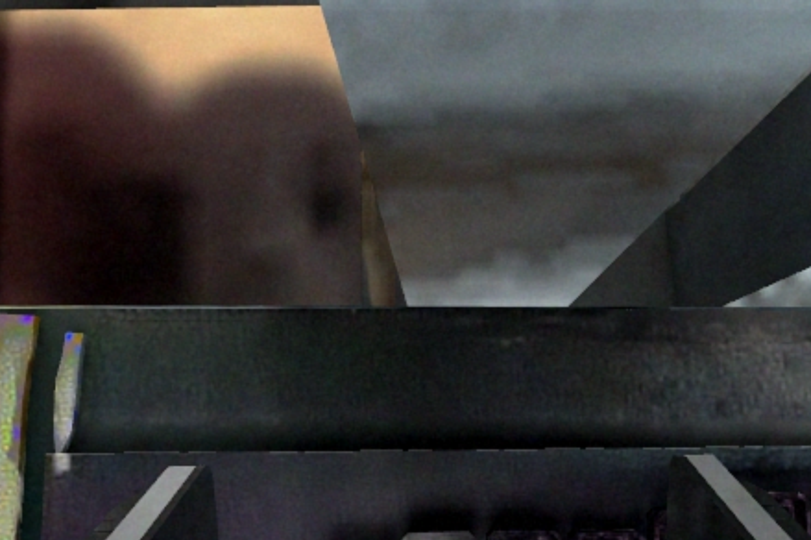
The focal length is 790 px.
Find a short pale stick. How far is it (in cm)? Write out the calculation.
Pixel: (71, 400)
Edges: (61, 452), (73, 333)
Size in pixels = √((73 − 61)² + (452 − 333)²) = 120 px
True size ≈ 3.0 cm
Depth = focal length × true size ÷ size in pixels = 790 × 3.0 ÷ 120 = 19.8 cm
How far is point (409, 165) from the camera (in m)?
0.293
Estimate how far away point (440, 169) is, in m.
0.301
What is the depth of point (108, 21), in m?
0.602
